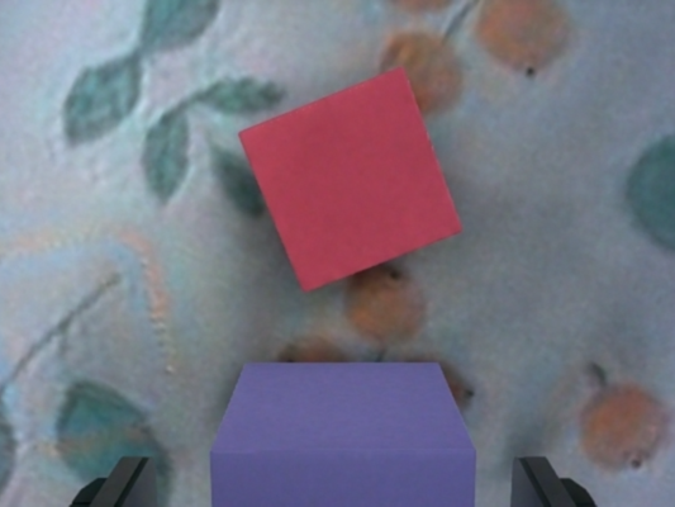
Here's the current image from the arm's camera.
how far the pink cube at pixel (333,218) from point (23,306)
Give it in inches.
Approx. 3.6 inches
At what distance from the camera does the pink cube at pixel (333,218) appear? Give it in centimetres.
Approx. 13.7 centimetres
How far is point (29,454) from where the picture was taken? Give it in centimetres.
Approx. 18.5 centimetres
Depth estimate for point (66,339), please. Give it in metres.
Approx. 0.179 metres
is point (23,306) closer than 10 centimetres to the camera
No
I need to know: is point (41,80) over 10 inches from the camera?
No
